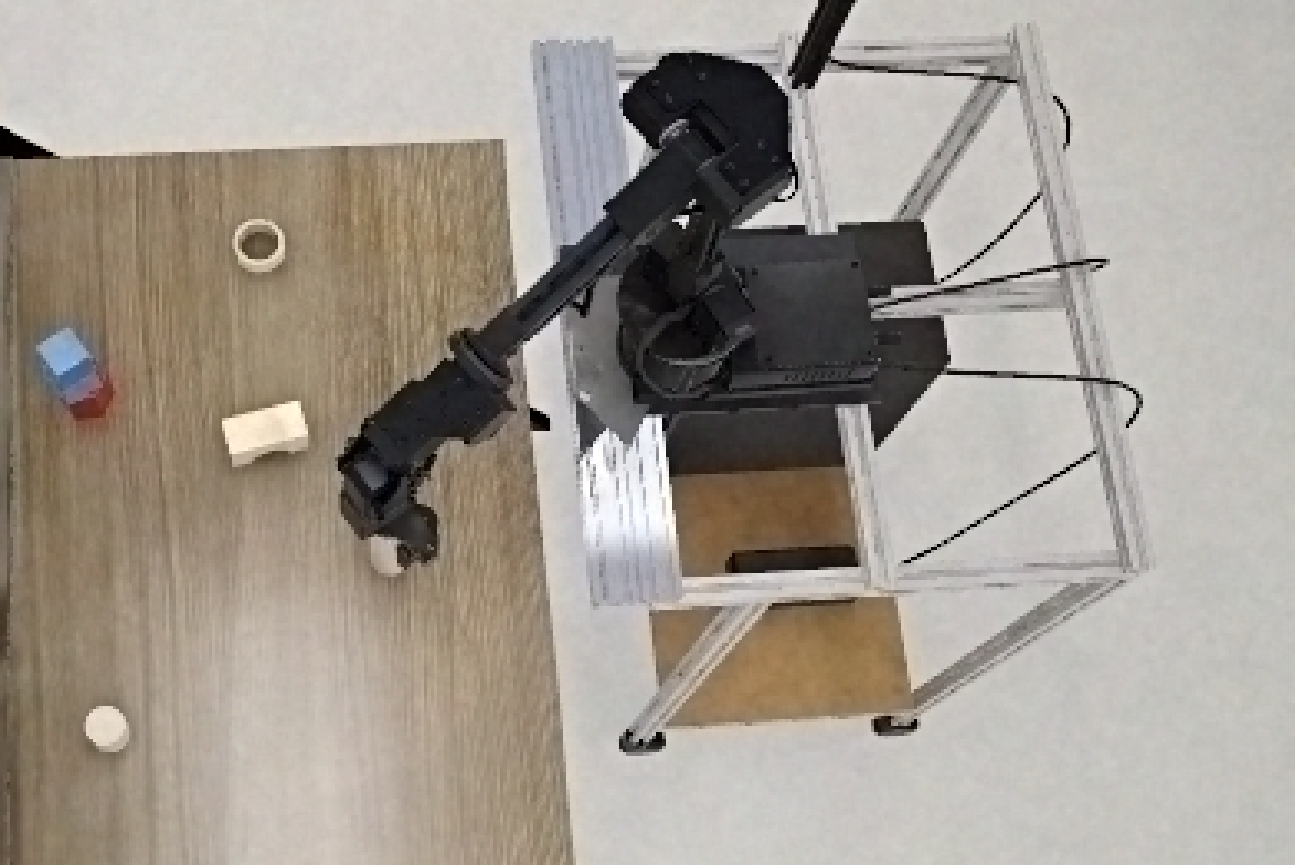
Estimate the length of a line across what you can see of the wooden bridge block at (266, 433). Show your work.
Physical span ≈ 6.2 cm
Edge pixels: (225, 444), (304, 424)
Apparent span = sqrt((304 - 225)^2 + (444 - 424)^2) = 81 px
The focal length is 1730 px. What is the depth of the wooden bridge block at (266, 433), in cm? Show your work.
Distance from the camera = focal length * physical span / apparent span = 1730 * 6.2 / 81 = 132.4 cm
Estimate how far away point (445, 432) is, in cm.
106.7
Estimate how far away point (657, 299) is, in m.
1.30
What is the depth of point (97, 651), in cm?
129.8
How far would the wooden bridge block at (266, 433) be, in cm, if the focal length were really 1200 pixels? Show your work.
Distance from the camera = focal length * physical span / apparent span = 1200 * 6.2 / 81 = 91.9 cm
